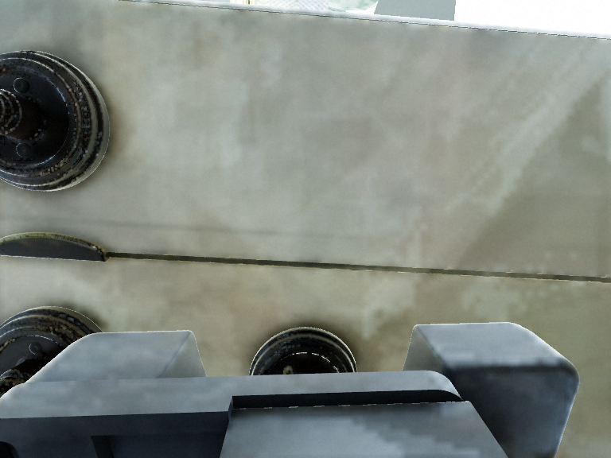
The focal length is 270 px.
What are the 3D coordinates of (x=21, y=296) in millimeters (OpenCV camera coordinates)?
(-159, 38, 151)

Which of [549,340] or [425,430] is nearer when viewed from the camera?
[425,430]

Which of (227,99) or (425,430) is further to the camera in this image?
(227,99)

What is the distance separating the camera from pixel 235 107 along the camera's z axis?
143 millimetres

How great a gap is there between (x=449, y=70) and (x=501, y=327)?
0.485ft

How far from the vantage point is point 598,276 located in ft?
0.518

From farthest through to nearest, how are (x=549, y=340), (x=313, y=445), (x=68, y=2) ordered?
(x=549, y=340), (x=68, y=2), (x=313, y=445)

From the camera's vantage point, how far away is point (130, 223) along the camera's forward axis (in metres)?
0.148

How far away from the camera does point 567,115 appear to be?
0.486 feet

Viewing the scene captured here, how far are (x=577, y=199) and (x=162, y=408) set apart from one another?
8.37 inches

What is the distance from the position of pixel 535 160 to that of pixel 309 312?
0.152 meters

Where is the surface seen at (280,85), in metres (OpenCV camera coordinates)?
(-0.013, -0.076, 0.143)

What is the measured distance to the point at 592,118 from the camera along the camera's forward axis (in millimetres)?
149

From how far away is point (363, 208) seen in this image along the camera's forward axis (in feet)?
0.493

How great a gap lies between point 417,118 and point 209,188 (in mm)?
119

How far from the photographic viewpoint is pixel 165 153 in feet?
0.474

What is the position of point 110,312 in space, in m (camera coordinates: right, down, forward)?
(-0.110, 0.047, 0.153)

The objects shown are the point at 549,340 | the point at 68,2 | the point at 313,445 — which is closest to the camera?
the point at 313,445

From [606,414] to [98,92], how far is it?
34.9cm

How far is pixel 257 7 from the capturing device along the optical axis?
14.1cm

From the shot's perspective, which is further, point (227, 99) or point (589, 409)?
point (589, 409)

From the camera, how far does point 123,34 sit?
138 millimetres

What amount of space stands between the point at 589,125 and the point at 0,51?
12.36 inches
